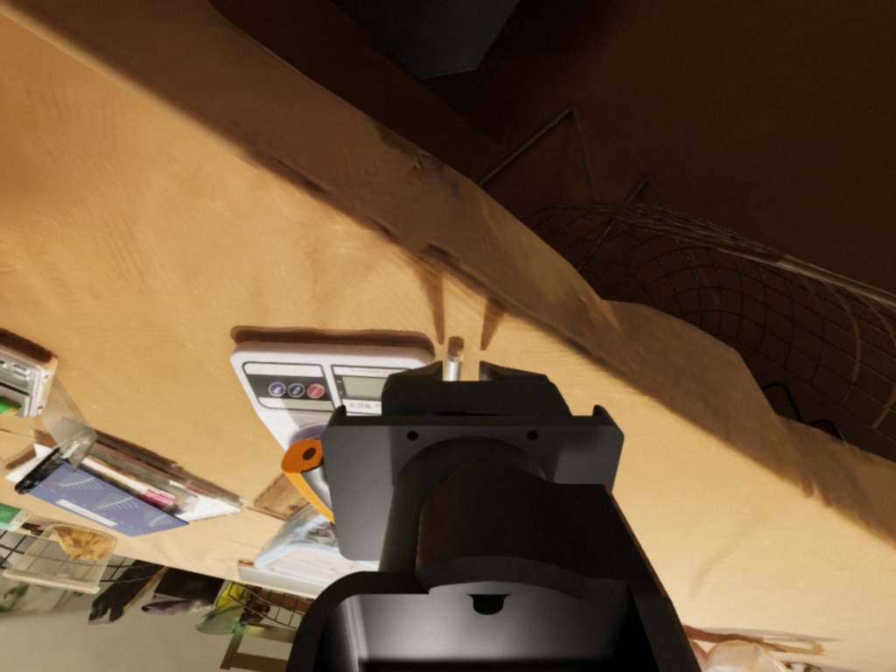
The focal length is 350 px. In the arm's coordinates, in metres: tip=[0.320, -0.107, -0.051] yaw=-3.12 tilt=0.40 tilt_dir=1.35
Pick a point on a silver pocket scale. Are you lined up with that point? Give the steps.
Silver pocket scale: at (53, 423)
Where the gripper would land: (461, 364)
Offset right in the picture ≈ -0.375 m
Offset up in the picture ≈ -0.113 m
Picture right, in the arm's axes = (cos(yaw), sin(yaw)) = (cos(-3.12), sin(-3.12)) = (-1.000, -0.022)
Picture up, in the arm's axes = (-sin(yaw), cos(yaw)) = (0.022, -1.000)
Move = offset right · picture right + offset up · picture up = -0.375 · (-1.000, -0.022) + (-0.113) · (0.022, -1.000) = (0.373, 0.121) m
New position = tip + move = (0.320, -0.107) + (0.373, 0.121) = (0.693, 0.014) m
Length of the move = √(0.373² + 0.121²) = 0.392 m
Lined up (within 0.02 m)? 0.392 ≥ 0.02, so no
